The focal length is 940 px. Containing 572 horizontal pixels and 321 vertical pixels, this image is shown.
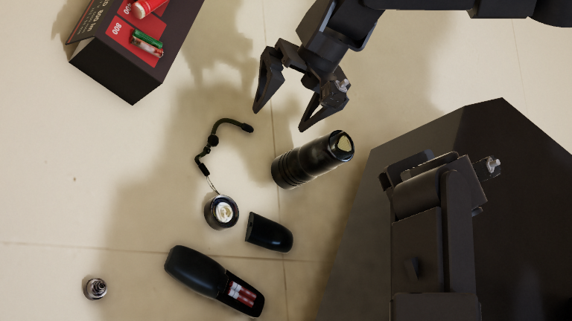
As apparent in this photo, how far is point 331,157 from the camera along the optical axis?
131.9cm

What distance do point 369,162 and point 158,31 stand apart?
40.7 cm

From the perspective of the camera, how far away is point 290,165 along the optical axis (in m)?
1.379

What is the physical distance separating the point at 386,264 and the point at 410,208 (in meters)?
0.274

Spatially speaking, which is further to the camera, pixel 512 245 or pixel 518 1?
pixel 512 245

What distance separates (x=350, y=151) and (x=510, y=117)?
0.826 feet

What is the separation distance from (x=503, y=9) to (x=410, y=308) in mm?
493

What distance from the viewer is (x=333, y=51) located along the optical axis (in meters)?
1.223

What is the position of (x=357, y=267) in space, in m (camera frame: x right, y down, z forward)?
(0.101, 0.151, 1.316)

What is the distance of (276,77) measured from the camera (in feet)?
4.022

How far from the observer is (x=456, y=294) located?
2.930 ft

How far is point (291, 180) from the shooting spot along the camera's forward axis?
139.6cm

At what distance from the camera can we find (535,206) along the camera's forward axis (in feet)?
4.452

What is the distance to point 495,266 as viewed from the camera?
127.0 centimetres

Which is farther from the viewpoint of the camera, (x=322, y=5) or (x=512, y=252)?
(x=512, y=252)

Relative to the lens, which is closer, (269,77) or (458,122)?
(269,77)

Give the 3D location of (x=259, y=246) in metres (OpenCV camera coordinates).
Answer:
(-0.038, 0.125, 1.366)
